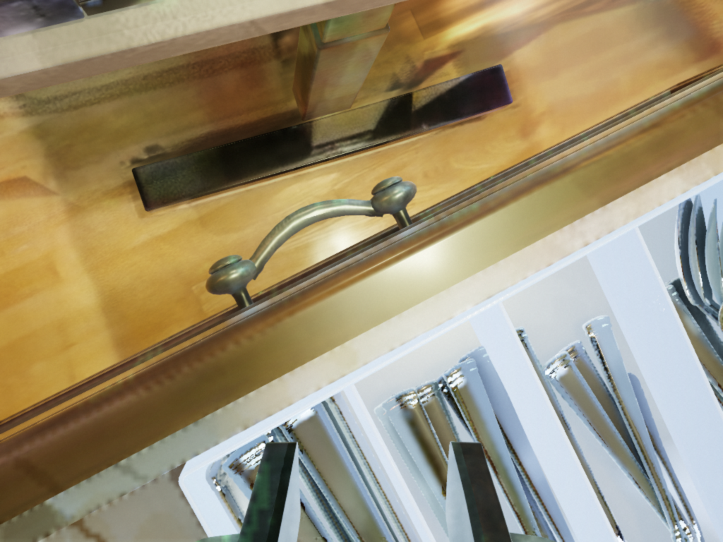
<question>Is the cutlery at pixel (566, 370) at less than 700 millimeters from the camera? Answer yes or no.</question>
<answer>Yes.</answer>
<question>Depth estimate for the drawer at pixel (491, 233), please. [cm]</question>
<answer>About 17.0 centimeters.</answer>
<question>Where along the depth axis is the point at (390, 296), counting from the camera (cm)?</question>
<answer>About 16.5 centimeters.</answer>
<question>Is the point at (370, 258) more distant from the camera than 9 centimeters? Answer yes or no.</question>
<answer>Yes.</answer>
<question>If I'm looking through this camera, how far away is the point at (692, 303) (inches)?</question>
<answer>About 11.3 inches.</answer>
